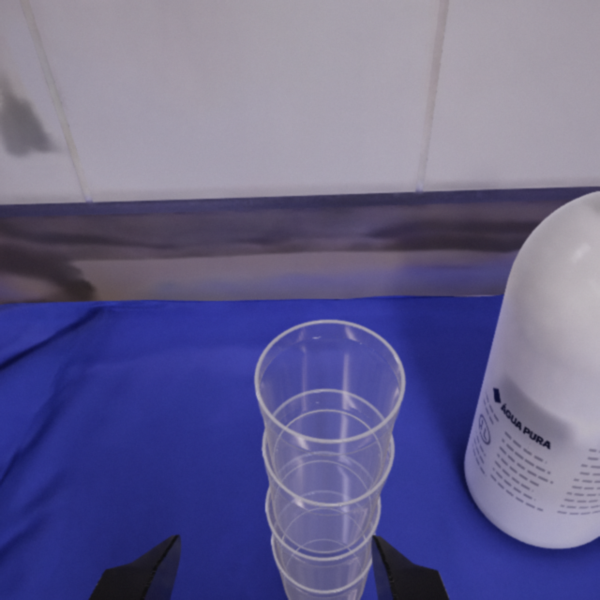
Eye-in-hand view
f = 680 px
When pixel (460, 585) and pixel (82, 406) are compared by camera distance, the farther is pixel (82, 406).
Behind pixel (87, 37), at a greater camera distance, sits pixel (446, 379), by 10.3 centimetres.
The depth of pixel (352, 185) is 41.4 centimetres.
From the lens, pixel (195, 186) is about 41.3 centimetres away.
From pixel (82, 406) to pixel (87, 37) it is 22.6 centimetres.
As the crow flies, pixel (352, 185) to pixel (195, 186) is 9.6 centimetres.
